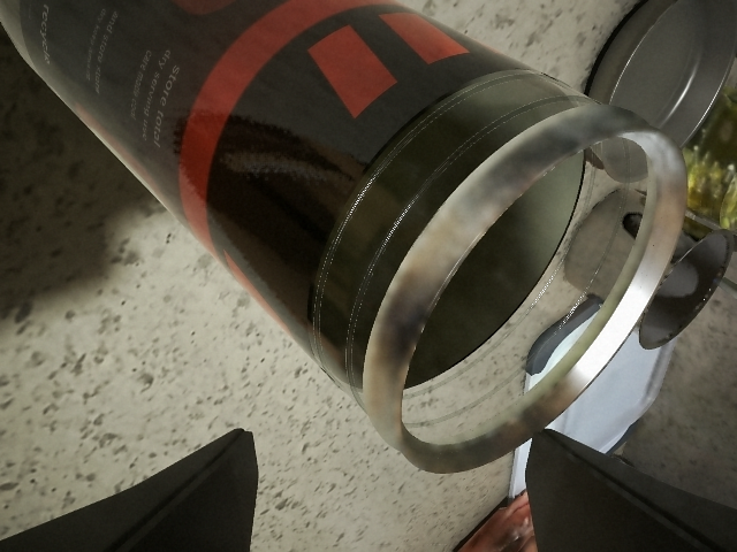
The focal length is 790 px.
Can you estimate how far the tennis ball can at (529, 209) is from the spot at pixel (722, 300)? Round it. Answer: 62 cm
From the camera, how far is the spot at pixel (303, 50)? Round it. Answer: 15 cm
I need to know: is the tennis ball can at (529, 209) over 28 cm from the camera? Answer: no
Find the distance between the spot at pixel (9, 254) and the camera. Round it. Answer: 31 cm
